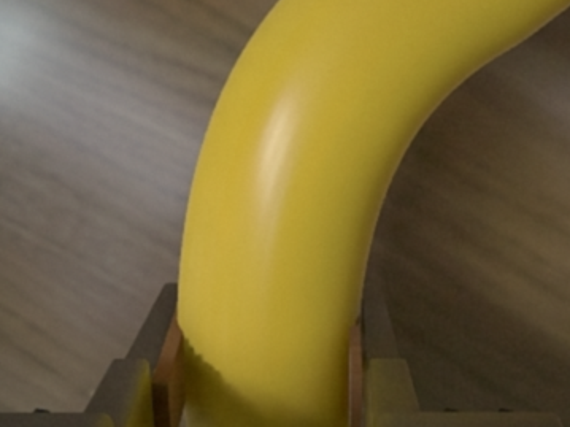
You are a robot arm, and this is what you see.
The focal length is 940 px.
> Compute the depth of the yellow toy banana at pixel (365, 72) in camera coordinates. Measure in meters. Just the number.
0.168
> Depth of the spot at pixel (359, 270) from the viewer in meters? Just the number.
0.181
> How far is the spot at pixel (15, 316) from me, looking through this camera in meters? Just the number.
0.253
> How far does the spot at pixel (338, 15) lie from the point of view of this shot in meters? Just the number.
0.168
> Can you tell how far the spot at pixel (164, 67) is from the camera in meters? Just the number.
0.245
> What's the camera depth reading for the spot at pixel (521, 81) in meters? Just the number.
0.242
> From this vantage point, how far off is the spot at pixel (0, 121) in meters? Just the number.
0.248
